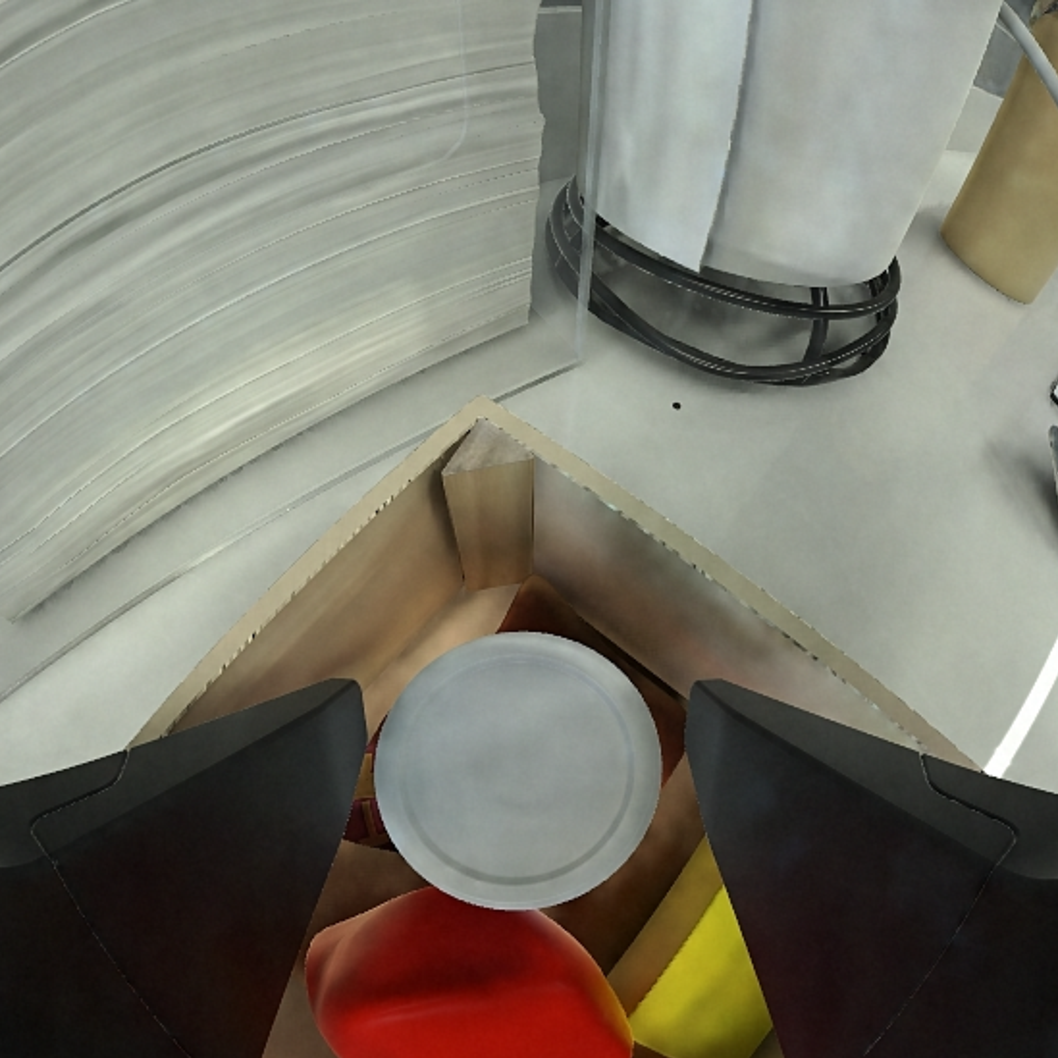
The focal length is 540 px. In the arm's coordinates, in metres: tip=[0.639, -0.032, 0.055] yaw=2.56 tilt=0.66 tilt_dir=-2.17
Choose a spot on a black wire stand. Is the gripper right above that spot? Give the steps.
Black wire stand: pixel (802, 370)
Where the gripper would land: (525, 724)
Offset right in the picture ≈ 0.098 m
Offset up in the picture ≈ 0.121 m
Picture right, in the arm's axes = (cos(yaw), sin(yaw)) = (cos(2.56), sin(2.56)) = (-0.836, 0.549)
Picture up, in the arm's axes = (-sin(yaw), cos(yaw)) = (-0.549, -0.836)
Move = offset right × picture right + offset up × picture up = 0.098 × (-0.836, 0.549) + 0.121 × (-0.549, -0.836) = (-0.148, -0.047) m
New position = tip + move = (0.639, -0.032) + (-0.148, -0.047) = (0.491, -0.079) m
Length of the move = √((-0.148)² + (-0.047)²) = 0.155 m
Lined up (within 0.02 m)? 0.155 ≥ 0.02, so no
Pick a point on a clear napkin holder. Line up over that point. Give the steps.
Clear napkin holder: pixel (463, 234)
Where the gripper would land: (525, 724)
Offset right in the picture ≈ -0.016 m
Offset up in the picture ≈ 0.114 m
Picture right, in the arm's axes = (cos(yaw), sin(yaw)) = (cos(2.56), sin(2.56)) = (-0.836, 0.549)
Picture up, in the arm's axes = (-sin(yaw), cos(yaw)) = (-0.549, -0.836)
Move = offset right × picture right + offset up × picture up = -0.016 × (-0.836, 0.549) + 0.114 × (-0.549, -0.836) = (-0.049, -0.104) m
New position = tip + move = (0.639, -0.032) + (-0.049, -0.104) = (0.590, -0.136) m
Length of the move = √((-0.049)² + (-0.104)²) = 0.115 m
Lined up before the move (within 0.02 m)? 0.115 ≥ 0.02, so no
